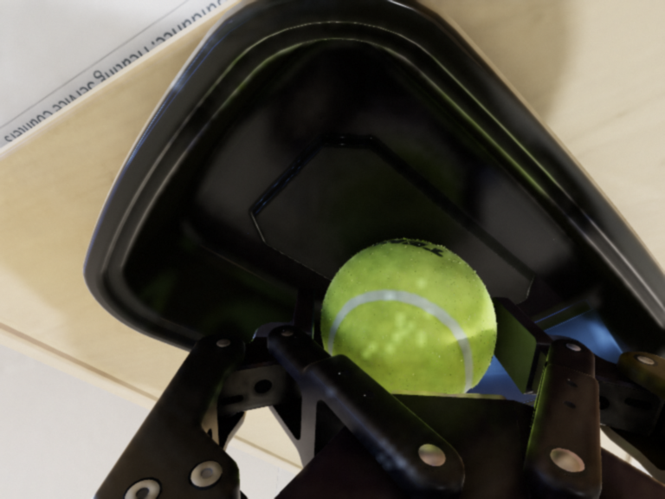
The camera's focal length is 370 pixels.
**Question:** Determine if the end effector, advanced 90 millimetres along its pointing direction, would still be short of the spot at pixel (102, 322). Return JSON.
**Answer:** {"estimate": false}

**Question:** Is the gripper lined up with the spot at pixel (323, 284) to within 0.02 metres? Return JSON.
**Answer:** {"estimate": false}

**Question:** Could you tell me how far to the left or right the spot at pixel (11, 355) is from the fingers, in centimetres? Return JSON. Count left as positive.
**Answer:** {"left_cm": 30.6}

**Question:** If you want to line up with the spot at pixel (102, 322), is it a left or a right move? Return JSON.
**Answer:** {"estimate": "left"}

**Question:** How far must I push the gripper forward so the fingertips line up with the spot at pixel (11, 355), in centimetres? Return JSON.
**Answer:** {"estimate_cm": 12.1}

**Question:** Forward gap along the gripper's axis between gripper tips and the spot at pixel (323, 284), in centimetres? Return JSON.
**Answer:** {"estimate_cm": 2.0}

